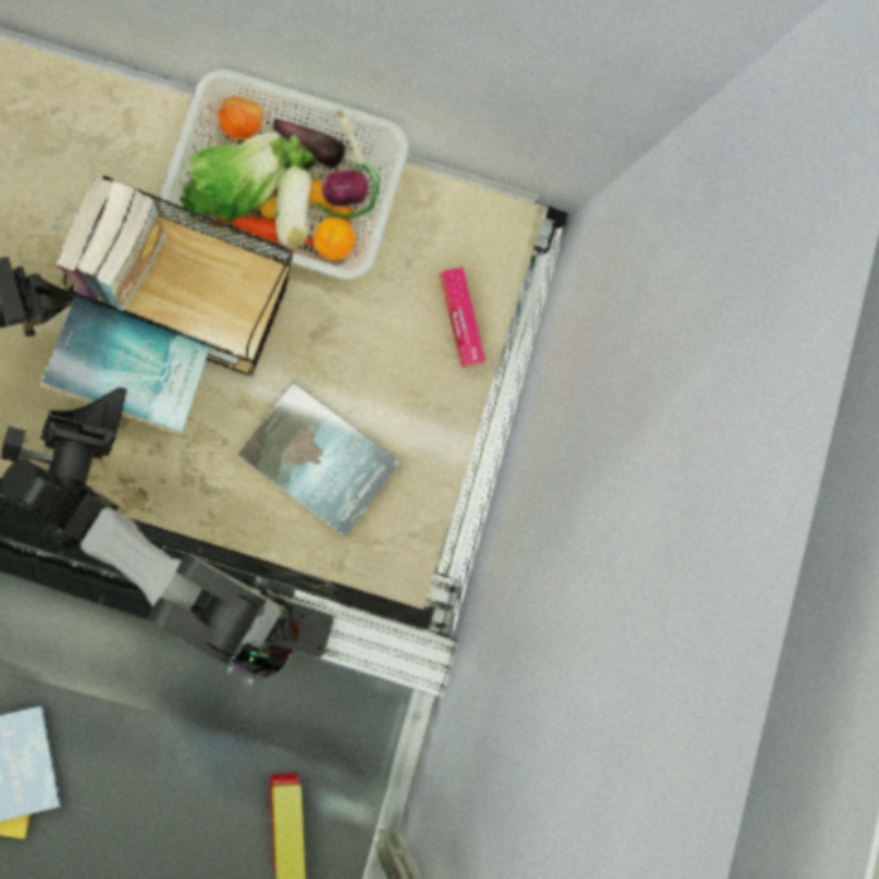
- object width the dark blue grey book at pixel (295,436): 0.5 feet
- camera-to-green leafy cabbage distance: 5.5 feet
